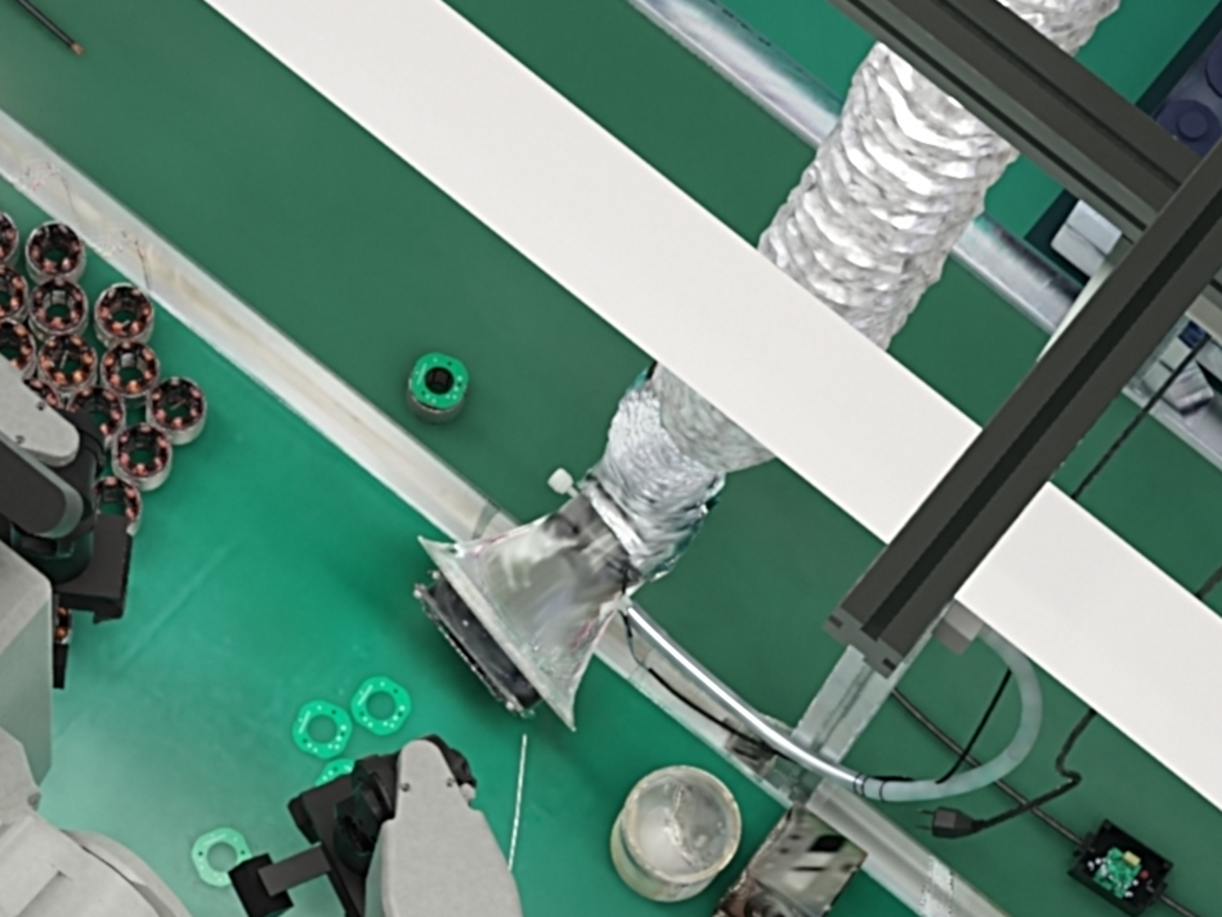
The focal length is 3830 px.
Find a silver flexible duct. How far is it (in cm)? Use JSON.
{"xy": [675, 447], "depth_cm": 264.1}
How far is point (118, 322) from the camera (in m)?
2.916
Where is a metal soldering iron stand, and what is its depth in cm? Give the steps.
Position in the image: (792, 896)
Opposite edges: (752, 856), (827, 911)
Span in pixels = √((827 - 752)² + (911 - 856)²) = 93 px
Real span ≈ 6.8 cm
Distance from the camera = focal length × real span / span in pixels = 3830 × 6.8 / 93 = 280.0 cm
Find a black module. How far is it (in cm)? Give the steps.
Position in the image: (1116, 866)
Opposite edges: (1081, 842), (1161, 896)
Span in pixels = √((1161 - 1081)² + (896 - 842)²) = 97 px
Real span ≈ 7.2 cm
Distance from the camera = focal length × real span / span in pixels = 3830 × 7.2 / 97 = 284.3 cm
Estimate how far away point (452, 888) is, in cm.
248.9
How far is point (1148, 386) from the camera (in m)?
2.966
